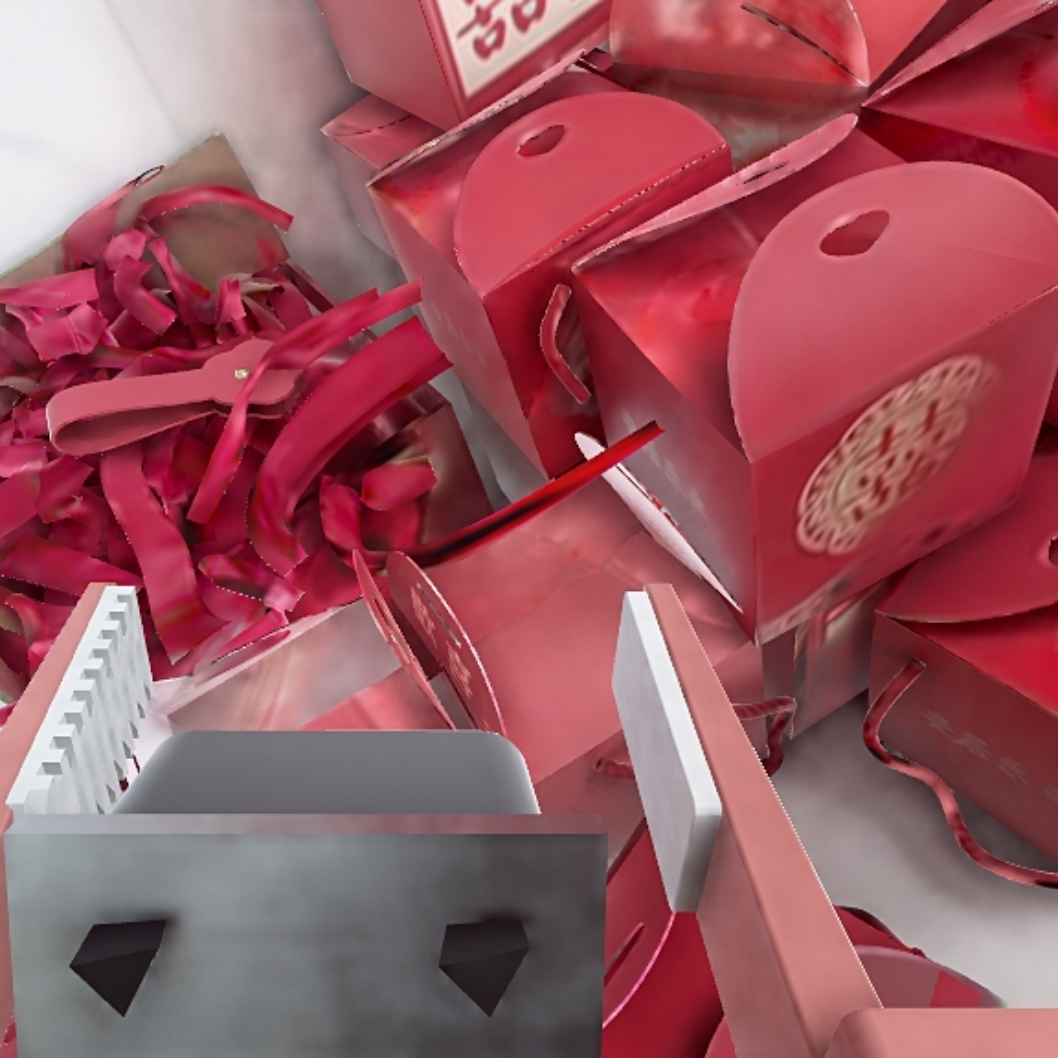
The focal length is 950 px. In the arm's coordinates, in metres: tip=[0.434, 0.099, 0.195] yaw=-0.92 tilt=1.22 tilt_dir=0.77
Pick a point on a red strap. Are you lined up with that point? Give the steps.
Red strap: pixel (184, 395)
Spot straight below the gripper: (608, 980)
Offset right in the picture ≈ -0.109 m
Offset up in the picture ≈ 0.169 m
Picture right, in the arm's axes = (cos(yaw), sin(yaw)) = (cos(-0.92), sin(-0.92)) = (0.606, -0.796)
Picture up, in the arm's axes = (-sin(yaw), cos(yaw)) = (0.796, 0.606)
Move = offset right × picture right + offset up × picture up = -0.109 × (0.606, -0.796) + 0.169 × (0.796, 0.606) = (0.068, 0.189) m
New position = tip + move = (0.434, 0.099) + (0.068, 0.189) = (0.502, 0.288) m
Length of the move = √(0.068² + 0.189²) = 0.201 m
Lined up (within 0.02 m)? 0.201 ≥ 0.02, so no
